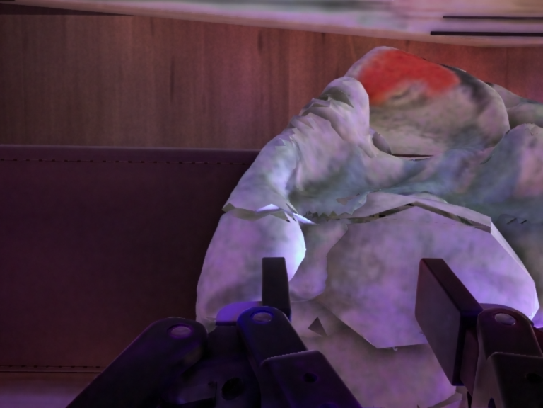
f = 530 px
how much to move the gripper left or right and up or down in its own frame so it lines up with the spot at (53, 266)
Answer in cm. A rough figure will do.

Left: 12 cm; down: 2 cm.

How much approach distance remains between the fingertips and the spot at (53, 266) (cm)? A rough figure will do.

6 cm.

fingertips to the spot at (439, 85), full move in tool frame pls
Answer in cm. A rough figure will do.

Right: 6 cm; up: 5 cm; forward: 11 cm.

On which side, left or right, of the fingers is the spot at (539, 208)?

Right.

